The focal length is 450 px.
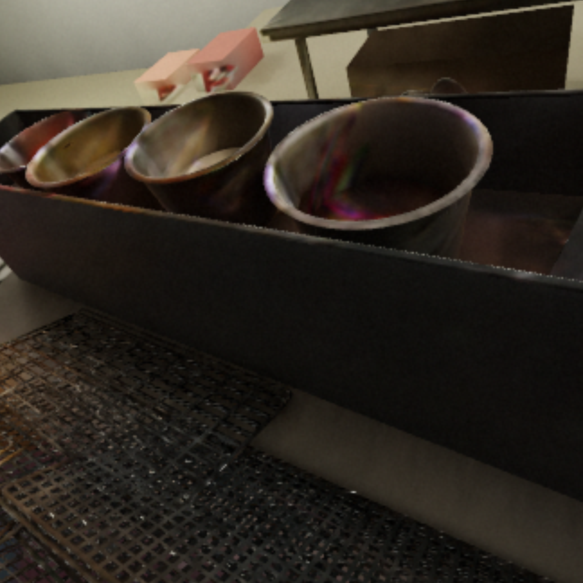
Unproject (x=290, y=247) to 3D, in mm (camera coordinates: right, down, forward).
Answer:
(-4, -35, 325)

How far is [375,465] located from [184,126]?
39.1cm

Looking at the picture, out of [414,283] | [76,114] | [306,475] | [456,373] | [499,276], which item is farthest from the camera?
[76,114]

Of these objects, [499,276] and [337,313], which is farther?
[337,313]

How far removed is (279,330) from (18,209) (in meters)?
0.36

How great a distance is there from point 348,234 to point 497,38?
5.506 feet

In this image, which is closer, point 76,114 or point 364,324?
point 364,324

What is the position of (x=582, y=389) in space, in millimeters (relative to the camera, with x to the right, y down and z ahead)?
(162, 49, 316)

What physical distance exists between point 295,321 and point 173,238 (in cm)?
12.9

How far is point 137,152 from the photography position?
44.1cm

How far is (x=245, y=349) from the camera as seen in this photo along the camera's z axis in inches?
20.41

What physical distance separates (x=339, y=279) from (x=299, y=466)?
0.23 metres

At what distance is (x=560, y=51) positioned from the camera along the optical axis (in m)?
1.46

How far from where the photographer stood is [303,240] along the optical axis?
0.31m

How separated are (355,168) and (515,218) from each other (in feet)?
0.45

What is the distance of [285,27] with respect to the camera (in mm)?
1286

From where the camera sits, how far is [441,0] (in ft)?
3.64

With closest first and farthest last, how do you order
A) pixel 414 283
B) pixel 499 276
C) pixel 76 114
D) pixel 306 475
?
1. pixel 499 276
2. pixel 414 283
3. pixel 306 475
4. pixel 76 114

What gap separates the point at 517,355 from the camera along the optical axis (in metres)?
0.32

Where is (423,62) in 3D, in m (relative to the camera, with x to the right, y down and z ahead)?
(0.472, -0.850, 1.620)

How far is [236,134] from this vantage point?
49.2cm

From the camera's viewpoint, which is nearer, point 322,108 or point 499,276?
point 499,276

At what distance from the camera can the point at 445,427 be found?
44.1 centimetres
